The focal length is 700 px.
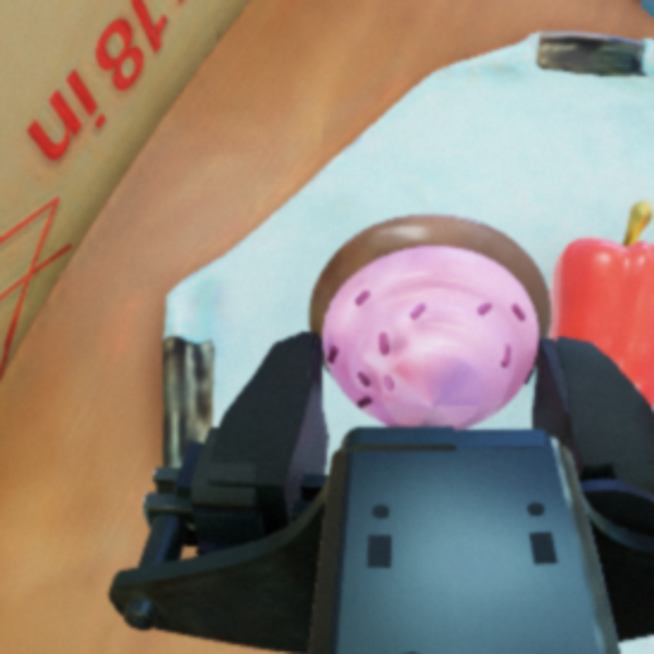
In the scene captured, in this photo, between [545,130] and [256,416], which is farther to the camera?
[545,130]

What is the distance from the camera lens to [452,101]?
279 mm

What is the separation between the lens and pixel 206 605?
0.321 feet

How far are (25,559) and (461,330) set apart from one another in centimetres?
19.3

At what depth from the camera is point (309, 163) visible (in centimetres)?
27.7

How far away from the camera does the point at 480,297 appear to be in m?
0.13

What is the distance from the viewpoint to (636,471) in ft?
0.33

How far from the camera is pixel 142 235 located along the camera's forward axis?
0.889 ft

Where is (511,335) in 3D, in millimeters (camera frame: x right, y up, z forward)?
(37, -2, 136)

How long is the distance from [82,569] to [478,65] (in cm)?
25.5

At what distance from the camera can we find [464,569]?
0.06 meters

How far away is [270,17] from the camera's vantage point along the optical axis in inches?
11.91

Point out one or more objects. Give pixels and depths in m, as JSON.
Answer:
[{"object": "cupcake", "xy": [449, 290], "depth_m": 0.132}]

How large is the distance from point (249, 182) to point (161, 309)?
6.2 centimetres

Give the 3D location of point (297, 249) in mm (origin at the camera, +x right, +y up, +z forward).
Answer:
(-11, 29, 263)

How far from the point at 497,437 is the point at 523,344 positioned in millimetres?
64
